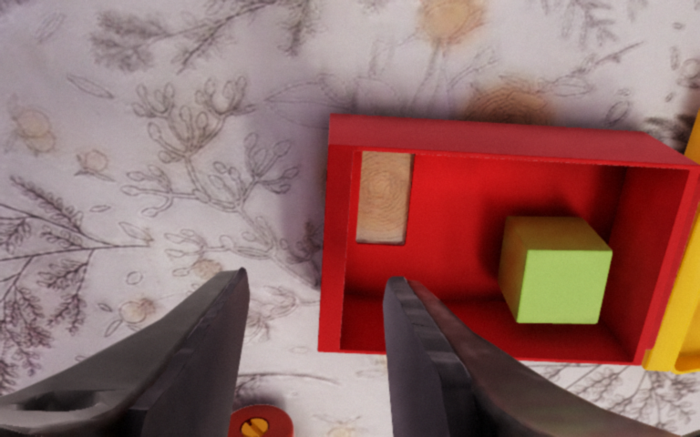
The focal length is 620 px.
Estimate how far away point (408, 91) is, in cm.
18.5
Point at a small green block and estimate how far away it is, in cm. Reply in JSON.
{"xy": [542, 250], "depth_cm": 17.6}
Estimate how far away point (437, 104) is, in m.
0.187
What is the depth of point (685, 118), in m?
0.190
